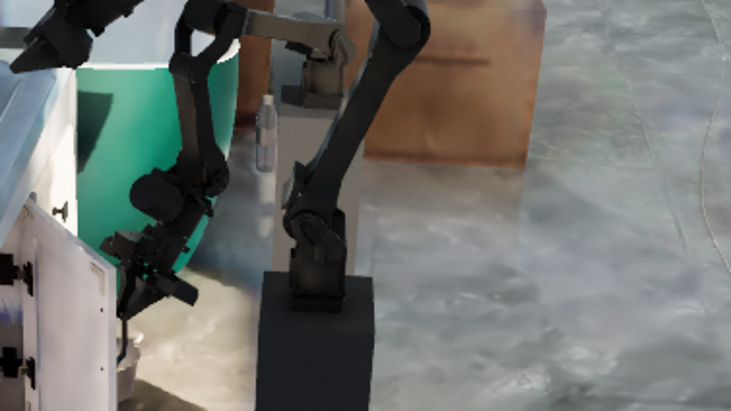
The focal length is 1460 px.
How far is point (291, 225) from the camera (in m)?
1.713
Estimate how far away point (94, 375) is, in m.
2.251
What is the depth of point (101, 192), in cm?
301.9
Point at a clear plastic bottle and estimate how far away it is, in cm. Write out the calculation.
Pixel: (270, 134)
Edges: (264, 172), (268, 95)
Size in the image = √((268 − 264)² + (172 − 95)²) = 77 px
Real size ≈ 21.9 cm
Distance = focal length × real size ÷ size in the image = 1460 × 21.9 ÷ 77 = 415.2 cm
